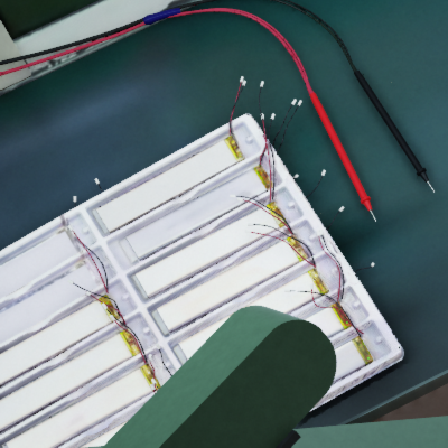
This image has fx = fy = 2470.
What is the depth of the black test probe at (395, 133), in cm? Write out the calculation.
Actual size: about 12.6 cm
Edge pixels: (354, 72), (434, 190)
Size in the image = sqrt((434 - 354)^2 + (190 - 72)^2) = 143 px
Depth = focal length * actual size / size in the image = 2470 * 12.6 / 143 = 217.6 cm
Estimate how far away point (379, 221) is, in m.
2.038
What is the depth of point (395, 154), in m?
2.062
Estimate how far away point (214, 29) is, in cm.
210.8
